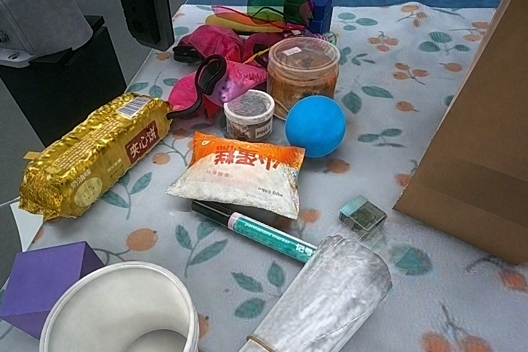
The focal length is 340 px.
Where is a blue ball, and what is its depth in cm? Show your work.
Pixel: (324, 125)
Edges: (291, 108), (339, 143)
Size in pixels = sqrt((339 - 291)^2 + (143 - 108)^2) = 59 px
Real size ≈ 6.1 cm
Distance = focal length * real size / size in pixels = 340 * 6.1 / 59 = 35.2 cm
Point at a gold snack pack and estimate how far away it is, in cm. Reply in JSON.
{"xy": [67, 186], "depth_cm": 30.4}
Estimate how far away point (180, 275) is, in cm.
29.0
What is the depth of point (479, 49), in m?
0.22
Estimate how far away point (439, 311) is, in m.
0.26
